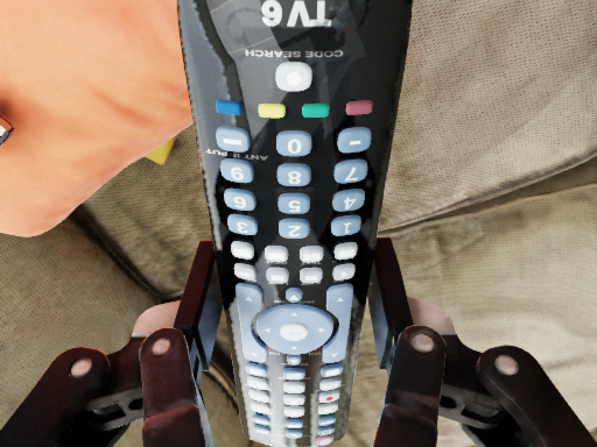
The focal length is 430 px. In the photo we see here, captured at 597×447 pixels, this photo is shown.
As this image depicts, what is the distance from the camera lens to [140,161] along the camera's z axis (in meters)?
0.467

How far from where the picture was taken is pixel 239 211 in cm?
11.4

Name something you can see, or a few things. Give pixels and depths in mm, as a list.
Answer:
- black remote controller (308, 139): 98 mm

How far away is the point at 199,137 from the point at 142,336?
5.6 centimetres

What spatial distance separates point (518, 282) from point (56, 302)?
517 millimetres

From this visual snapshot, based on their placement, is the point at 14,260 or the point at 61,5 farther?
the point at 14,260

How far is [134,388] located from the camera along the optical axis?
0.106m

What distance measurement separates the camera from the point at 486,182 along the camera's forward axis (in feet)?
1.466

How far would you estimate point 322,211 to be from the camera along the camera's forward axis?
0.113 m

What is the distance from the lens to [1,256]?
1.357 ft

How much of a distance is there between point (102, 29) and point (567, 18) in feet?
1.190

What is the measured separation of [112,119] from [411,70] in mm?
258

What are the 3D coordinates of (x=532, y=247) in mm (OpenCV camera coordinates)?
(259, 27, 481)

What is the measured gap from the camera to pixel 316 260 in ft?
0.398

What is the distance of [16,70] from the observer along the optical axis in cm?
20.8

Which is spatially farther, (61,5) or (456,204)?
(456,204)

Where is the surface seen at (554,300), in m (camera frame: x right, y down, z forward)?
(0.310, 0.094, 0.524)

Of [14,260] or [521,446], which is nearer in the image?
[521,446]
